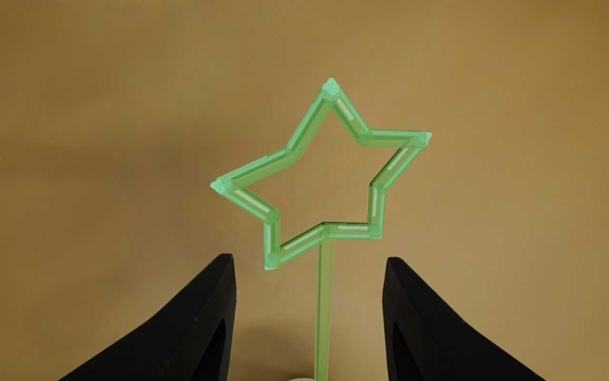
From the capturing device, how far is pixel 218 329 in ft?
0.330

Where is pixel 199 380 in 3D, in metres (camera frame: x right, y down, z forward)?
(-0.021, 0.039, 0.095)

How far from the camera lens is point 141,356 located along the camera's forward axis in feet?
0.214

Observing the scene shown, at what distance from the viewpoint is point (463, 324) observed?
7.6cm

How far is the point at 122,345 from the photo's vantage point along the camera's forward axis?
68 mm

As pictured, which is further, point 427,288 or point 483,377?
point 427,288

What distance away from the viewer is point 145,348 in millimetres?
67

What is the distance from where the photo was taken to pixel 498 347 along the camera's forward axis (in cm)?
6.9

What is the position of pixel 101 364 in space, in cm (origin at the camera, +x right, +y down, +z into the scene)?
(-2.7, 2.4, 6.3)

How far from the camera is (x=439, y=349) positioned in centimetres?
6.9

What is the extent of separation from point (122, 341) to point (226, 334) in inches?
1.38

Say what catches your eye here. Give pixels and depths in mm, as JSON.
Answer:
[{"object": "green star-topped stick", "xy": [302, 136], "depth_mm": 84}]

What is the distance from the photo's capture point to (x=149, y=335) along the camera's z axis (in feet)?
0.232

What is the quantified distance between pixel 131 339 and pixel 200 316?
0.013m

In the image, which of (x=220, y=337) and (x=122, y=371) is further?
(x=220, y=337)

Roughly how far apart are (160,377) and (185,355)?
0.010 m
